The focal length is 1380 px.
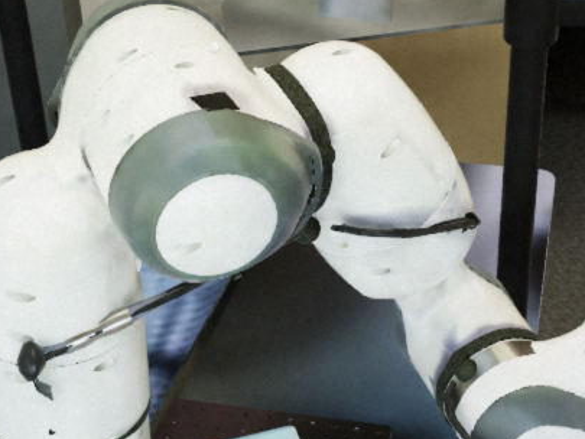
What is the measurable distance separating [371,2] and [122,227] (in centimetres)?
157.1

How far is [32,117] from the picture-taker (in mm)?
1533

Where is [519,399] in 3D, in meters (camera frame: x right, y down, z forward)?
(0.168, 0.133, 1.019)

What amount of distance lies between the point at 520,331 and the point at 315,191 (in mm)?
332

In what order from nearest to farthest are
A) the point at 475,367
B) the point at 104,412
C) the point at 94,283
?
the point at 94,283 < the point at 104,412 < the point at 475,367

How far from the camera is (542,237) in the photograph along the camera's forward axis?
6.004ft

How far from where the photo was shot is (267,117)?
77.6 cm

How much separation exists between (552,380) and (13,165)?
1.453 ft

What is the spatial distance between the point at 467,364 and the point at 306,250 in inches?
31.39

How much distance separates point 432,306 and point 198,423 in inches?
21.43

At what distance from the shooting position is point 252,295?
1763 millimetres

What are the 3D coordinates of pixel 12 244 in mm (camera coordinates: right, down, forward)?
(-160, 14, 799)

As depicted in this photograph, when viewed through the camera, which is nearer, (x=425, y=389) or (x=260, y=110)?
(x=260, y=110)

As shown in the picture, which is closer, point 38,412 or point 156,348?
point 38,412

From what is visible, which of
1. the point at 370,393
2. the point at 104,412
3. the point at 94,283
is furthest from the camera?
the point at 370,393

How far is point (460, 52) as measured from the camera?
2.718 meters

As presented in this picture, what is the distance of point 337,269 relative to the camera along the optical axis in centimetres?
90.5

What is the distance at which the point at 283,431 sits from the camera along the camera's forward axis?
4.873 feet

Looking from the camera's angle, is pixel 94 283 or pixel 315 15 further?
pixel 315 15

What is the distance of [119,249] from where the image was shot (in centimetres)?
83.3

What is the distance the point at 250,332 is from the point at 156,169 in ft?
3.237

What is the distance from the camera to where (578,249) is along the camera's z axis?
299.0 cm

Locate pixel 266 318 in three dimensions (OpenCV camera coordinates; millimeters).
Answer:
(-32, 123, 1726)
